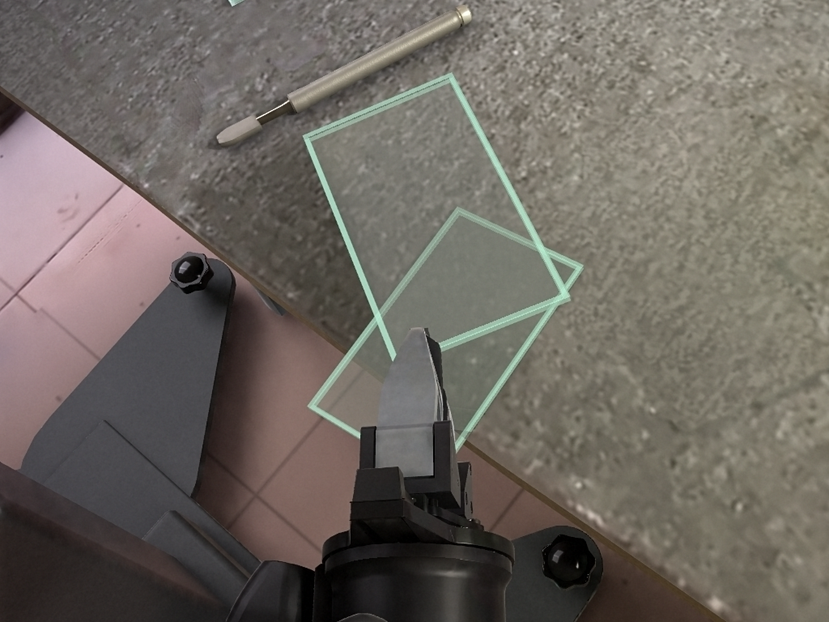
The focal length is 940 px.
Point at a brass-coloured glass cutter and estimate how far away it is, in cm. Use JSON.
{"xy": [304, 99], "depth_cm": 62.6}
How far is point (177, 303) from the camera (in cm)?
145.5
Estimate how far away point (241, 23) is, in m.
0.68
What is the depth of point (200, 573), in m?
1.17
